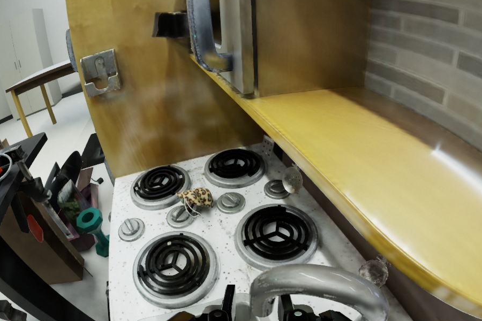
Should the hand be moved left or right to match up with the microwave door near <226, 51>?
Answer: Left.
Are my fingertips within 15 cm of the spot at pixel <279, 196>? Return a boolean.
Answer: False
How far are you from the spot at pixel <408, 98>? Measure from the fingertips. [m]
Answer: About 0.209 m.
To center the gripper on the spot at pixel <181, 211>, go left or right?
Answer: Left.
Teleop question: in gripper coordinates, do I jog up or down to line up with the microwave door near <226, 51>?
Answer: Up.
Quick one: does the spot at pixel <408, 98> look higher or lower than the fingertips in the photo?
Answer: Higher.
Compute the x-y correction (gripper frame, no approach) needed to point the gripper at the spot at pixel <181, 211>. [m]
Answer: Left 0.128 m and up 0.016 m.
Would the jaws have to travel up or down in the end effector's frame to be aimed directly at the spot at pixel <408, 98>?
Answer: Up.
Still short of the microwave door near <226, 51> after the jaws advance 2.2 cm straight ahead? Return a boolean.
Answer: True
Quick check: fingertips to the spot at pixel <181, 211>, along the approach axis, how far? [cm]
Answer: About 23.4 cm.
